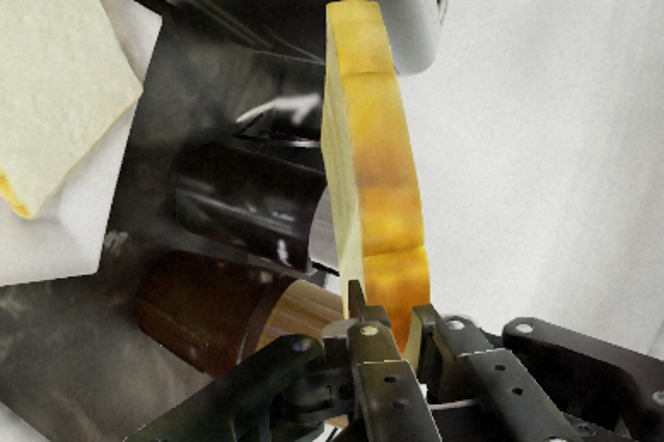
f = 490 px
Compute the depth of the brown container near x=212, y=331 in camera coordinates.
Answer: It's 36.4 centimeters away.
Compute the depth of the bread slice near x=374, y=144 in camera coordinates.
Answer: It's 15.5 centimeters away.
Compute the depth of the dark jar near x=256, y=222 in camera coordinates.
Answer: It's 38.8 centimeters away.
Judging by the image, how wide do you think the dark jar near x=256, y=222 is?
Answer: Around 8.3 centimeters across.
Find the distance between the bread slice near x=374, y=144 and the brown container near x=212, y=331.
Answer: Straight line: 25.4 centimeters.
